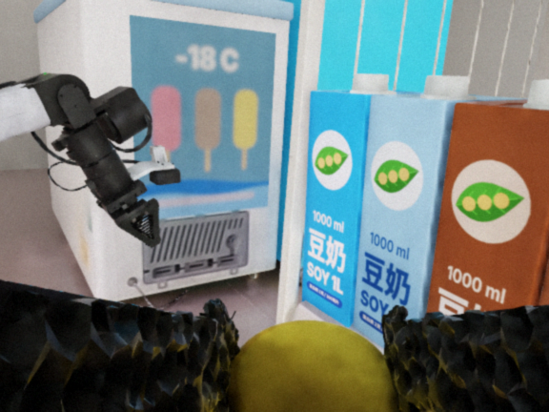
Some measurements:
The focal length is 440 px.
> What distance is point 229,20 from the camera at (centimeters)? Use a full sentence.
From the lens, point 229,20 is about 122.4 cm away.
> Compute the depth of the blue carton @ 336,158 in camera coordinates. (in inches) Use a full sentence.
The blue carton @ 336,158 has a depth from the camera of 13.3 in.
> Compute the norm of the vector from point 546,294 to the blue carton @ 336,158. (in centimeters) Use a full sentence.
In the real scene, point 546,294 and the blue carton @ 336,158 are separated by 16.6 cm, point to point.
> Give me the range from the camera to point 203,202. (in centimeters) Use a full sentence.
The distance between the lens and point 203,202 is 132.5 cm.
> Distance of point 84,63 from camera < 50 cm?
no
